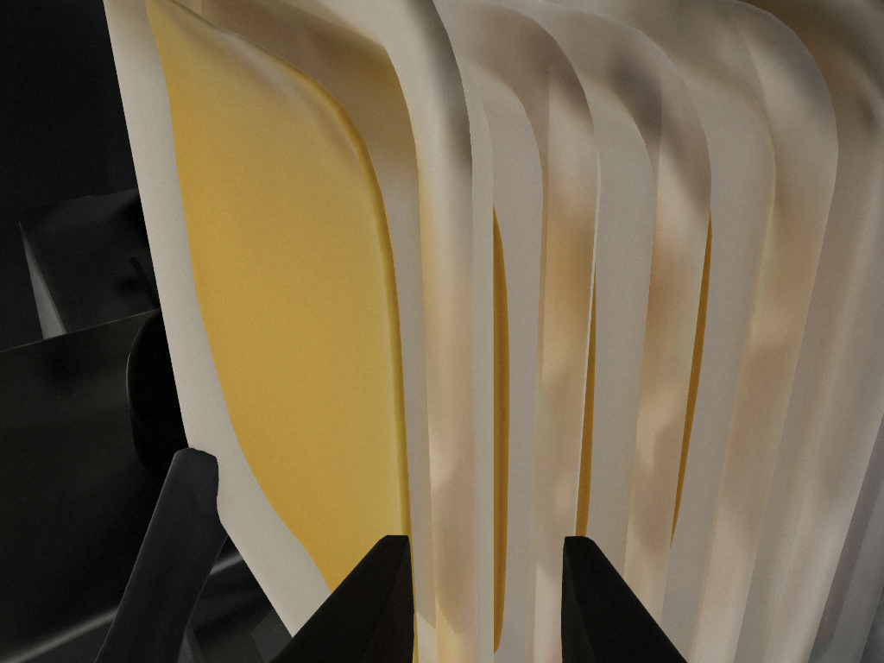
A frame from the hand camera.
Tell me if the point at (612,173) is further right than the fingers. -> Yes
Sighting down the gripper, is the point at (595,194) within 0.75 inches of that line? -> No
what correction lines the end effector up with the point at (382,363)? horizontal and vertical
I need it in inches. -> Left by 0.6 inches, then up by 0.6 inches
If the gripper moves 1 inch in the direction it points, is it still short of the point at (612,173), or not? -> Yes
